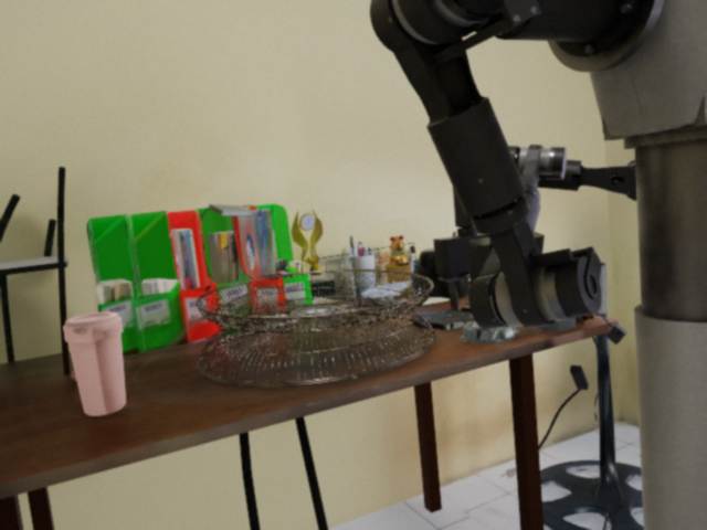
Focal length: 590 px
Depth check: which is nearer the camera, the pink tumbler or the green file holder near (x=158, y=316)?
=> pink tumbler
